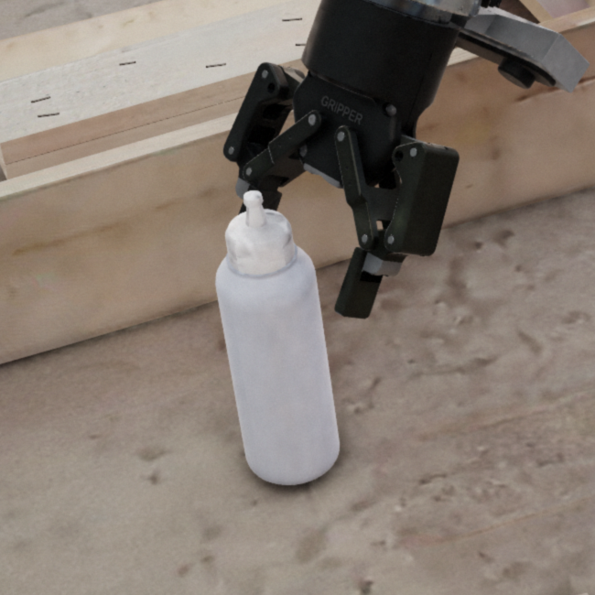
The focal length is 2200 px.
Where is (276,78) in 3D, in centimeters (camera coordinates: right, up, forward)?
(-1.1, 12.1, 121.1)

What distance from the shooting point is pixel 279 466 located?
124.7 cm

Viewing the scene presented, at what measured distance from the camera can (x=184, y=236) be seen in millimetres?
1368

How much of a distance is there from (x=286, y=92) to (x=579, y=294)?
26.6 centimetres

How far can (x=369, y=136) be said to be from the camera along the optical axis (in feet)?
3.807

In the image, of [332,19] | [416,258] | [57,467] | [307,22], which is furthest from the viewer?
[307,22]

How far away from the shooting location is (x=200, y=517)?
1.251 m

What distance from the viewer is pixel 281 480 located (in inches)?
49.34

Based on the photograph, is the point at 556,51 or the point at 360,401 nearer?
the point at 556,51

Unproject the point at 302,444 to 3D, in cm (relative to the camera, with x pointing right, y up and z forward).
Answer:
(0.3, -8.3, 123.8)

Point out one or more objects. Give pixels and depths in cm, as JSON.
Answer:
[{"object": "white bottle", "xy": [275, 386], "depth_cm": 121.1}]

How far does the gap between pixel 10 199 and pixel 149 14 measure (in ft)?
1.157

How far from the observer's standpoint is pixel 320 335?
121.3 cm

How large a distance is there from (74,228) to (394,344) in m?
0.208

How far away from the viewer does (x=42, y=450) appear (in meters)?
1.311

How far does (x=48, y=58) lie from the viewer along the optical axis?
1584 millimetres

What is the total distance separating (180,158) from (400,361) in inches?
7.14

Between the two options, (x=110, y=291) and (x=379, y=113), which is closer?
(x=379, y=113)
